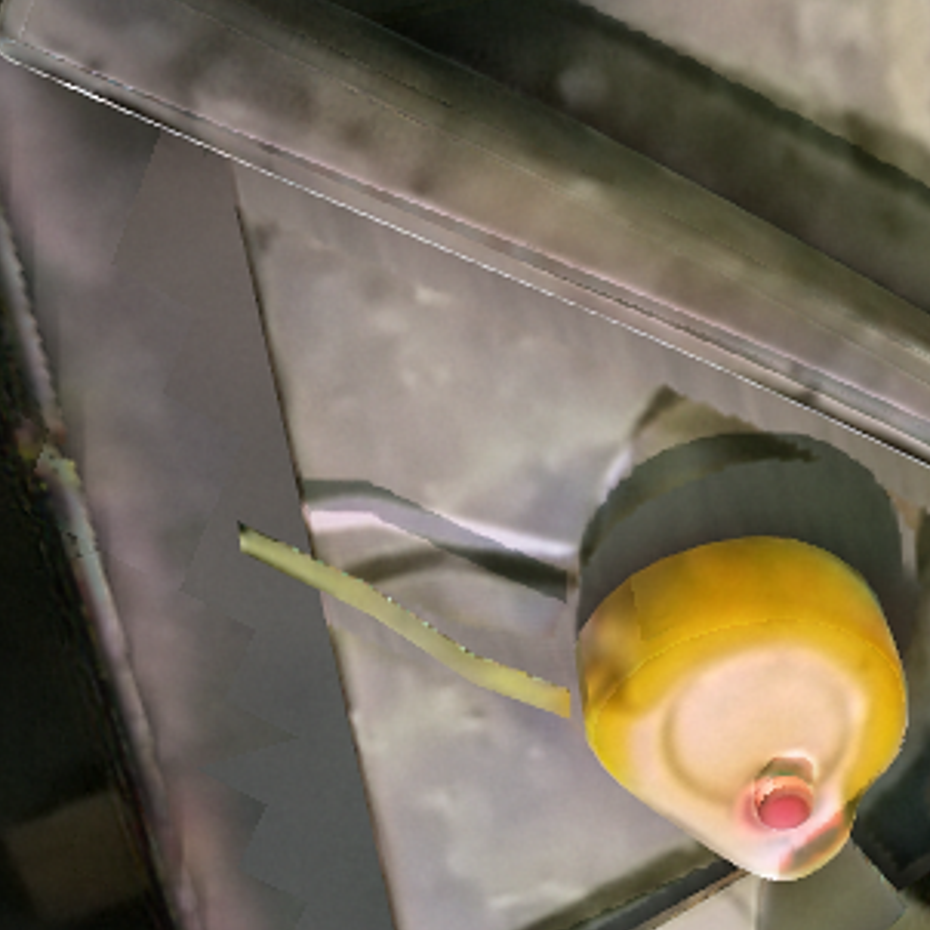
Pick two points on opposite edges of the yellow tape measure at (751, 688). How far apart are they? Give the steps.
Real span ≈ 6.2 cm
Edge pixels: (610, 594), (880, 774)
Apparent span = √((880 − 610)² + (774 − 594)²) = 324 px
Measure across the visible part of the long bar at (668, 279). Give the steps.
Real span ≈ 2.8 cm
Edge pixels: (644, 335), (708, 191)
Apparent span = √((708 − 644)² + (335 − 191)²) = 158 px
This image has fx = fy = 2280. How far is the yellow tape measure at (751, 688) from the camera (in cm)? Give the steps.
Depth = focal length × real span ÷ apparent span = 2280 × 6.2 ÷ 324 = 43.6 cm
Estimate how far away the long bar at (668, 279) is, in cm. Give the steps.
Depth = focal length × real span ÷ apparent span = 2280 × 2.8 ÷ 158 = 40.4 cm
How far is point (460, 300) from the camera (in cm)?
41.3
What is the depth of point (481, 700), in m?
0.46
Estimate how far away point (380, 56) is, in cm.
37.1
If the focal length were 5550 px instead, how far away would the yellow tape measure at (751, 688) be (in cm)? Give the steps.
Depth = focal length × real span ÷ apparent span = 5550 × 6.2 ÷ 324 = 106.2 cm
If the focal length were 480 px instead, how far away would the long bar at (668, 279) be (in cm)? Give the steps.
Depth = focal length × real span ÷ apparent span = 480 × 2.8 ÷ 158 = 8.5 cm
